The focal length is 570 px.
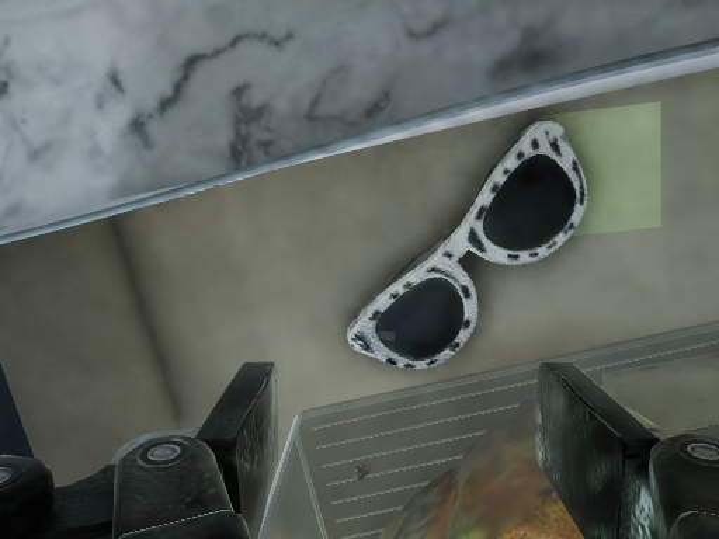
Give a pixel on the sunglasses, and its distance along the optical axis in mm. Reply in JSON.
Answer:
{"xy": [524, 176], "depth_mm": 219}

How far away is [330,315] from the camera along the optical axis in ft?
0.82

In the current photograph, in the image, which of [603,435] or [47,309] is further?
[47,309]

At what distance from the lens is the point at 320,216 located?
24.2cm

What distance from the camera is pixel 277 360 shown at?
0.838 ft

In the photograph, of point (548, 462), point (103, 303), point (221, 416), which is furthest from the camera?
point (103, 303)

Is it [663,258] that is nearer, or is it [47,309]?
[47,309]

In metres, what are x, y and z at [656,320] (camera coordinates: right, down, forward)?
(0.131, 0.023, 0.251)

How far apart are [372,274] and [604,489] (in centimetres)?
16.7

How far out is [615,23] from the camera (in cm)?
22.8

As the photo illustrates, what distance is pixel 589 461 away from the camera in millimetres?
90

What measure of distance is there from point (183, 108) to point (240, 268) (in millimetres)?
70

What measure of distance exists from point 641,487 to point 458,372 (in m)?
0.18

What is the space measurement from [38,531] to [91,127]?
20.7 centimetres

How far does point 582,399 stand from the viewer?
0.314 feet

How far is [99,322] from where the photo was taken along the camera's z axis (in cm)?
21.4

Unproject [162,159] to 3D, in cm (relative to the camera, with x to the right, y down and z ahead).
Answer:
(-8.3, -4.6, 23.9)

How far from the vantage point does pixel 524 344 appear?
0.832ft
